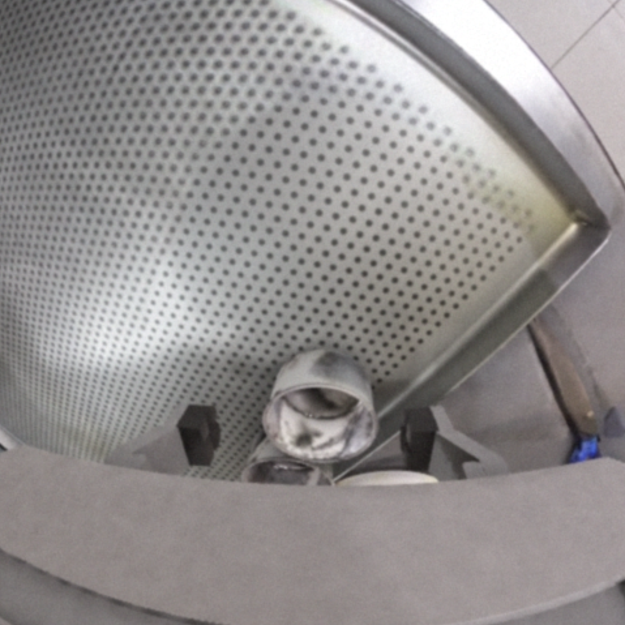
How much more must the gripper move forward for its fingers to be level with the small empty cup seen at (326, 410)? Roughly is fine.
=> Approximately 0.02 m.
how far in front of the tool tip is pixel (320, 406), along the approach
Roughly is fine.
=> Pixel (320, 406) is 0.02 m ahead.
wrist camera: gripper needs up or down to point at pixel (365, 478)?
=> Down from the camera's view.
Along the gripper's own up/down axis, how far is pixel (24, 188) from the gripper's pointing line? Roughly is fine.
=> I'd say 0.10 m up.
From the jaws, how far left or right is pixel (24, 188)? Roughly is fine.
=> Roughly 0.12 m left.
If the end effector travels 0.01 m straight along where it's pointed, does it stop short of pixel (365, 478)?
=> yep
